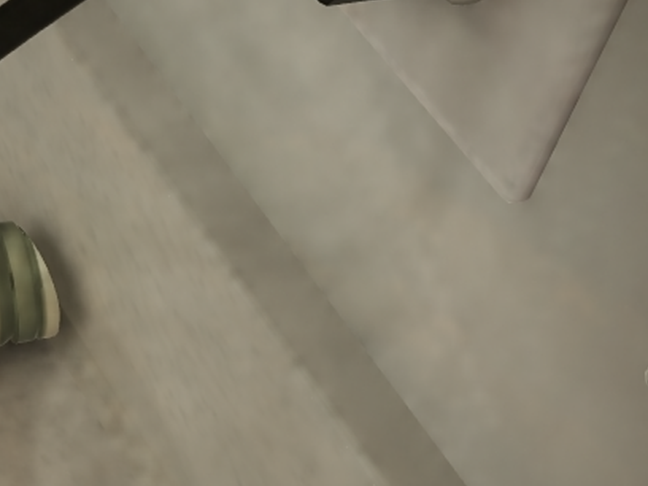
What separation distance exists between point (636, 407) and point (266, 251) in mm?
101

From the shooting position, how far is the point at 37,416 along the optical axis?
0.385m

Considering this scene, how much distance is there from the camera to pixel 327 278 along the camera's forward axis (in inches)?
11.76

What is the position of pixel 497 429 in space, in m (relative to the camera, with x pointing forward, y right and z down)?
(0.265, 0.032, 0.034)

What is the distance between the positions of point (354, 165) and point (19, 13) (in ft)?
0.334

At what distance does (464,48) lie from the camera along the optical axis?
22.8cm

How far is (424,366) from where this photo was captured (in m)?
0.279

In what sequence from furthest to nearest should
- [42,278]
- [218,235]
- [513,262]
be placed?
1. [42,278]
2. [218,235]
3. [513,262]

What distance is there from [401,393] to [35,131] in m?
0.133

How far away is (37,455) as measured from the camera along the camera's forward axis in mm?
378

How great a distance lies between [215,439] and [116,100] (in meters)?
0.083

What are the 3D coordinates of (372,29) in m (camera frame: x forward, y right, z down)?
(0.248, 0.008, -0.036)

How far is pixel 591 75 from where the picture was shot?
0.212m

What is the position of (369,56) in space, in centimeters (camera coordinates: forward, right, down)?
(25.8, 0.8, -3.3)

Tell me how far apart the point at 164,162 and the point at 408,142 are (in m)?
0.077

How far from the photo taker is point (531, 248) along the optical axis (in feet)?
0.780

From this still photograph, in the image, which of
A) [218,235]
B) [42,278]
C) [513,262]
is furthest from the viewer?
[42,278]

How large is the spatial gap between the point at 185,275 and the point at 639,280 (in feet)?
0.421

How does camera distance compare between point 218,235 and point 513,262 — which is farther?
point 218,235

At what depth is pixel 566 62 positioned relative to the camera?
0.210 meters

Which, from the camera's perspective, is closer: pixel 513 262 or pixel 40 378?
pixel 513 262

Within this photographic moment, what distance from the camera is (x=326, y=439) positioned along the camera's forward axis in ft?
0.950
